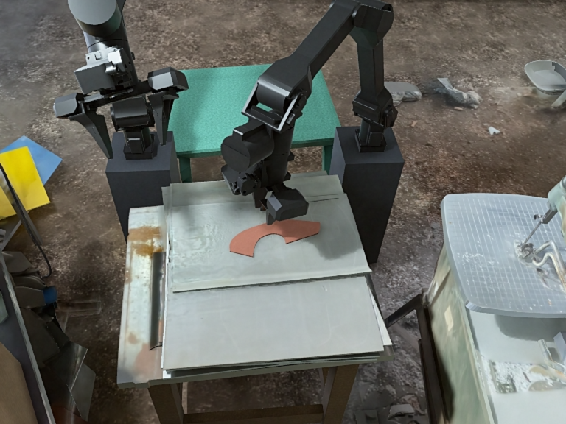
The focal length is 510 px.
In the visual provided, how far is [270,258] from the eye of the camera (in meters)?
0.939

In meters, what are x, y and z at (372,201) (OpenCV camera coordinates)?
(0.224, -0.027, 1.287)

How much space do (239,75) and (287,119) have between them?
831 mm

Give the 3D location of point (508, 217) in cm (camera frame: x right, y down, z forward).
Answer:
(41.8, 1.0, 95.2)

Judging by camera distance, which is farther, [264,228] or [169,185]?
[169,185]

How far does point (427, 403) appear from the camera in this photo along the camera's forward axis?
1.117 meters

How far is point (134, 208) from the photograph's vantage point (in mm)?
1065

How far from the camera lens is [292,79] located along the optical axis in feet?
2.506

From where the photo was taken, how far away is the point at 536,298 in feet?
2.789

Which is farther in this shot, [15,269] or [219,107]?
[219,107]

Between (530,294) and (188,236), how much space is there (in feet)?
1.986

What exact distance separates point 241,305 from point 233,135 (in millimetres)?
297

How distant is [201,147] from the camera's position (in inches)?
52.79

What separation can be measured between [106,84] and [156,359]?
0.442m

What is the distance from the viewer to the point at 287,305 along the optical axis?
87.7 centimetres

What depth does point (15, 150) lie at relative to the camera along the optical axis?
1.575 metres

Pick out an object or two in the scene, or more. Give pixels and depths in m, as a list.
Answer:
- large grey sheet [330,329]: 0.848 m
- black strip [158,258]: 0.977 m

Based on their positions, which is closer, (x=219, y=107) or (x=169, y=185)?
(x=169, y=185)
